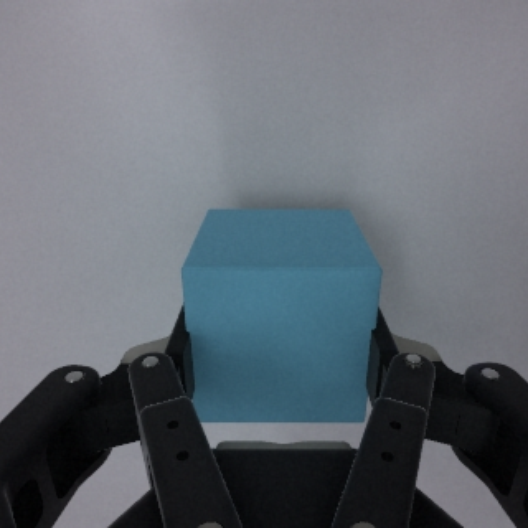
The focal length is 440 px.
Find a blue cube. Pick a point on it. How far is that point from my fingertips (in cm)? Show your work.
Where the fingertips would meet: pixel (279, 314), depth ≈ 17.1 cm
Blue cube: pixel (312, 327), depth ≈ 13.8 cm
Ahead = object depth - fingertip depth = 13.8 - 17.1 = -3.3 cm
Right of the fingertips ≈ 1.0 cm
Down from the fingertips ≈ 0.1 cm
Total distance = √(ahead² + right² + down²) = √((-3.3)² + 1.0² + 0.1²) = 3.4 cm
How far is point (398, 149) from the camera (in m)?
0.205
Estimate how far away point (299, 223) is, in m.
0.168
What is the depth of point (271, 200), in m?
0.215
